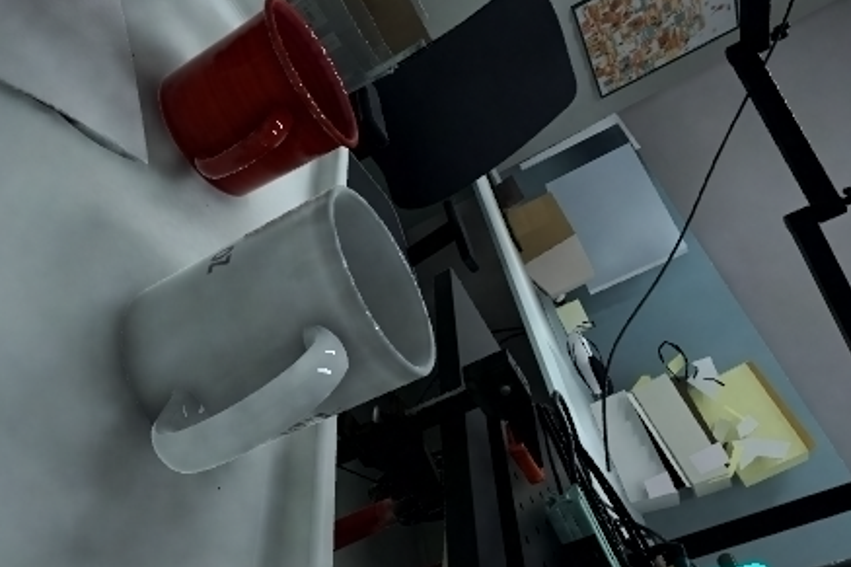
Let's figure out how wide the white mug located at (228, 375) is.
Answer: 7.5 cm
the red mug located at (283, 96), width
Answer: 7.9 cm
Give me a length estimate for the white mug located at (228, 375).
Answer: 12.3 cm
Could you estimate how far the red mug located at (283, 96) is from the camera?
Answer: 32.7 cm
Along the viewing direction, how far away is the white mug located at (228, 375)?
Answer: 22.7 cm
